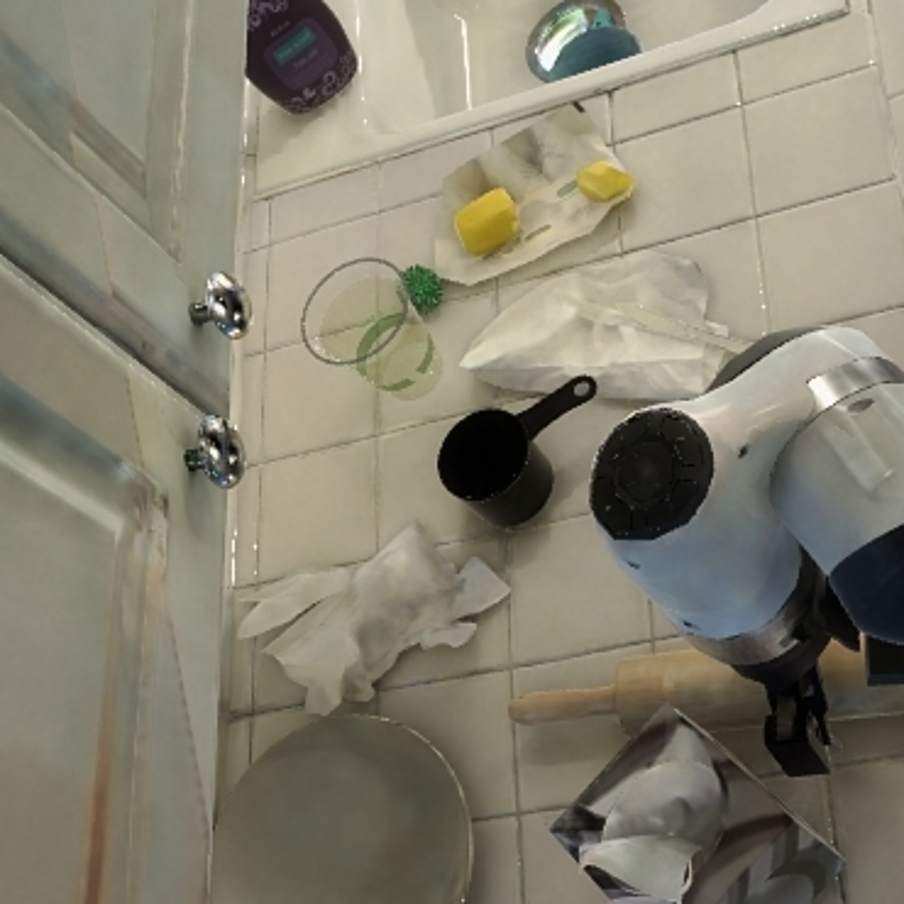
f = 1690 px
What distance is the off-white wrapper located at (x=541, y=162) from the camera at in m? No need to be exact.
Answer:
1.4
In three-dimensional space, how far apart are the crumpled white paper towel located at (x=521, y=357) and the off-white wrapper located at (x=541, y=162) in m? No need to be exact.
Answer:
0.2
